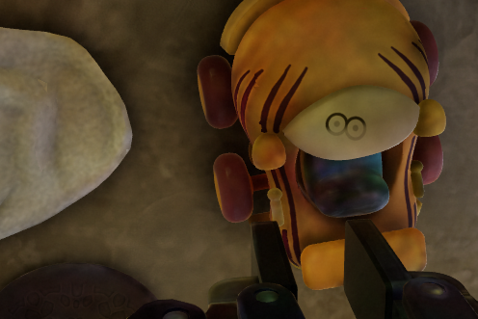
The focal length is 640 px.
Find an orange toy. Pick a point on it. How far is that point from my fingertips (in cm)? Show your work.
Where the fingertips would meet: at (309, 255), depth ~ 17.4 cm
Orange toy: at (339, 66), depth ~ 22.7 cm
Forward = object depth - fingertip depth = 22.7 - 17.4 = 5.3 cm
Right of the fingertips ~ 1.7 cm
Down from the fingertips ~ -5.8 cm
Total distance = sqrt(forward**2 + right**2 + down**2) = sqrt(5.3**2 + 1.7**2 + (-5.8)**2) = 8.0 cm
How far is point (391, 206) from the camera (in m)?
0.255
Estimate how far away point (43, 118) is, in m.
0.262
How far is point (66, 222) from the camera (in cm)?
29.0
